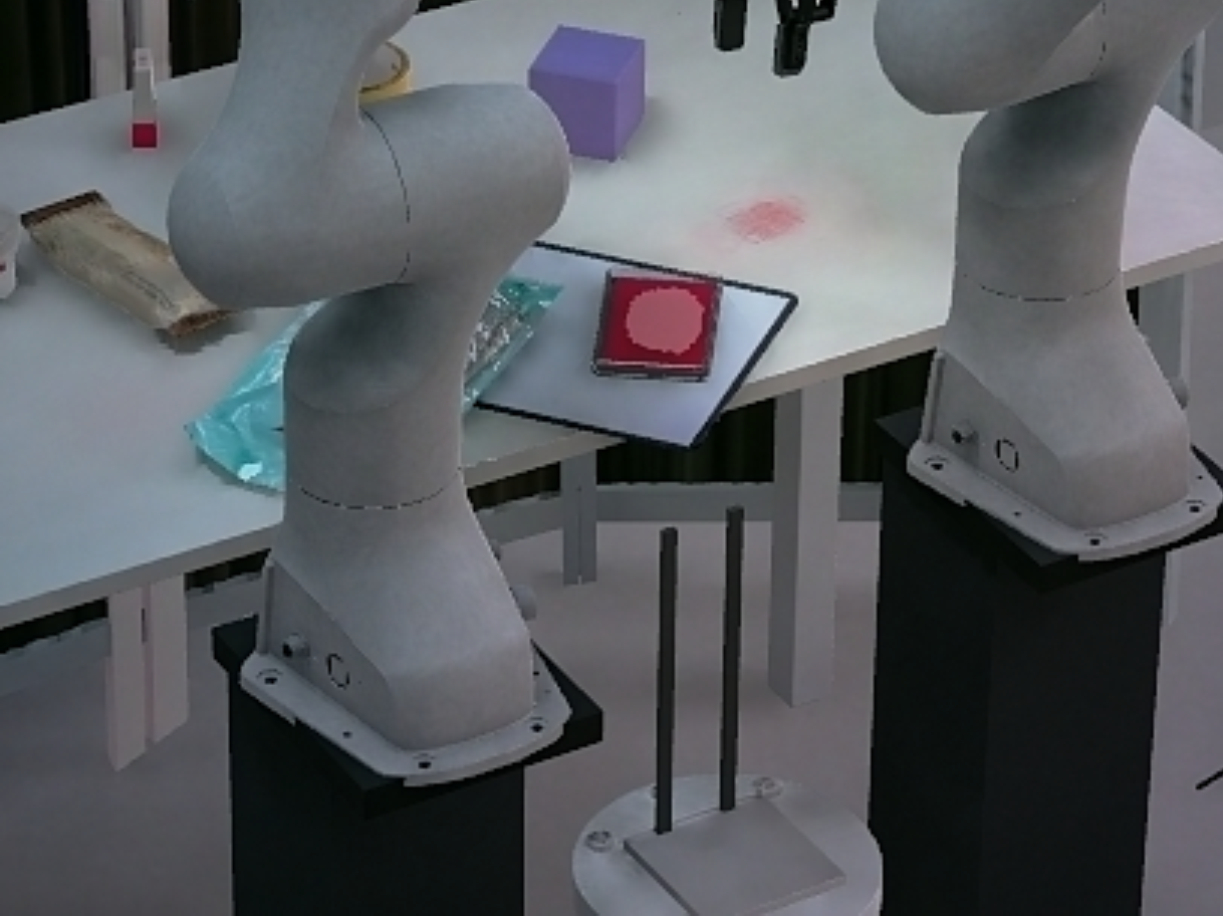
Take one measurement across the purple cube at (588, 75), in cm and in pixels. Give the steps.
Real size ≈ 9.5 cm
Endpoints: (575, 156), (596, 30)
Size in pixels = sqrt((596 - 575)^2 + (156 - 30)^2) = 128 px
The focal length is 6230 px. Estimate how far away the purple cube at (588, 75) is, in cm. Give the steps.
Distance = focal length * real size / size in pixels = 6230 * 9.5 / 128 = 462.4 cm
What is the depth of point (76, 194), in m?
4.459
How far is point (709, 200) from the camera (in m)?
4.474
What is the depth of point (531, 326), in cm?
428.8
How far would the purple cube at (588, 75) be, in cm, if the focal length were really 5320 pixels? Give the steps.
Distance = focal length * real size / size in pixels = 5320 * 9.5 / 128 = 394.8 cm
